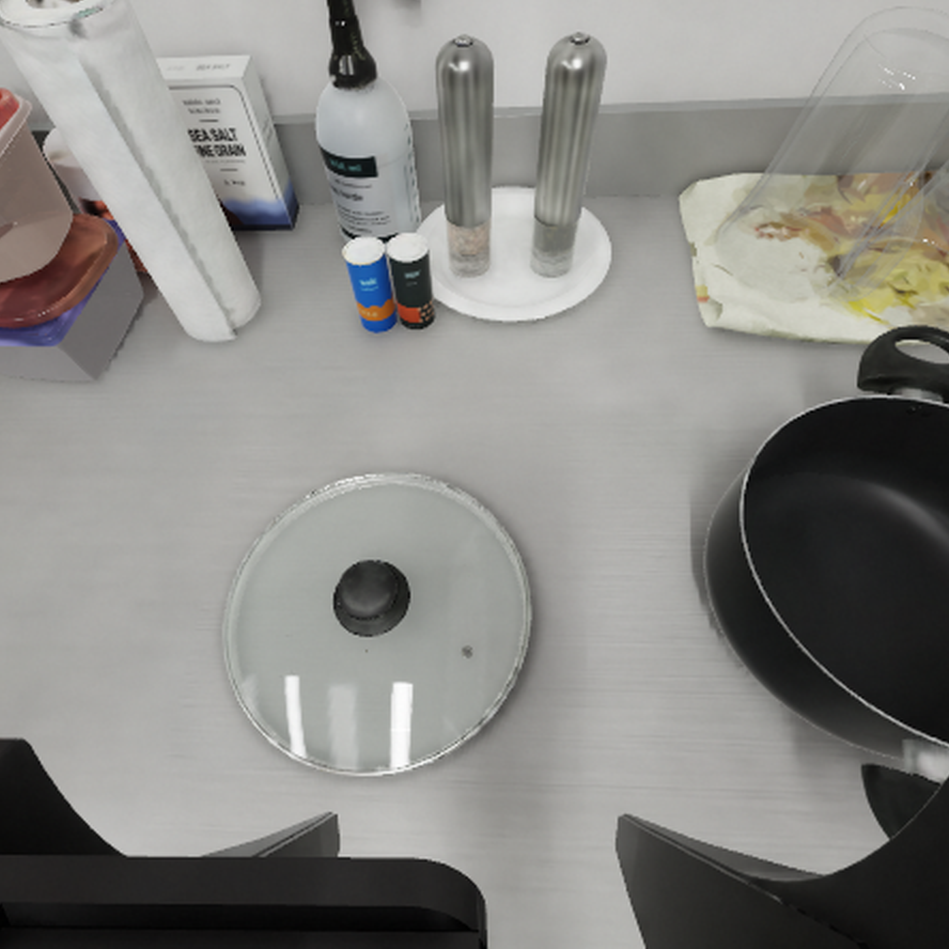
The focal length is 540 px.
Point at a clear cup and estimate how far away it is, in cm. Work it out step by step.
Position in the image: (826, 195)
Edge pixels: (799, 115), (923, 198)
Size in the image = sqrt((923 - 799)**2 + (198 - 115)**2) = 149 px
True size ~ 12.7 cm
Distance from the camera = focal length * true size / size in the image = 540 * 12.7 / 149 = 46.0 cm
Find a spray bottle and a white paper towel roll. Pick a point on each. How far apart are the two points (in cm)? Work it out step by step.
Spray bottle: at (358, 182), depth ~ 57.5 cm
White paper towel roll: at (161, 180), depth ~ 45.6 cm
Gap across the image ~ 15.9 cm
Depth gap = 57.5 - 45.6 = 11.9 cm
Straight-line distance = sqrt(gap across the image**2 + depth gap**2) = sqrt(15.9**2 + 11.9**2) = 19.9 cm
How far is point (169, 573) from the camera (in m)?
0.47
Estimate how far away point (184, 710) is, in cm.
41.4
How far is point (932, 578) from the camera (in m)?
0.43
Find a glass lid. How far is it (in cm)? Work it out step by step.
Position in the image: (332, 663)
Edge pixels: (264, 737), (489, 512)
Size in the image = sqrt((489 - 264)**2 + (737 - 512)**2) = 318 px
True size ~ 24.3 cm
Distance from the camera = focal length * true size / size in the image = 540 * 24.3 / 318 = 41.3 cm
